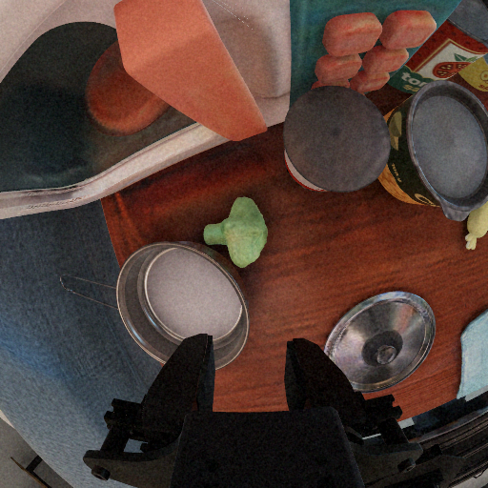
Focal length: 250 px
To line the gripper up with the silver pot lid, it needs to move 4.2 in right.
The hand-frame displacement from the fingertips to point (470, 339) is 7.8 in right, 1.5 in down and 1.1 in forward.
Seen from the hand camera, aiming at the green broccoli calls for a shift up.
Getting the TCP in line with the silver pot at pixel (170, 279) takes 2.3 in left and 0.4 in up.
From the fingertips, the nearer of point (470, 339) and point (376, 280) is point (376, 280).
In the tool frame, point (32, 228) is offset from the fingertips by 7.9 in left, 2.0 in up and 3.2 in forward.
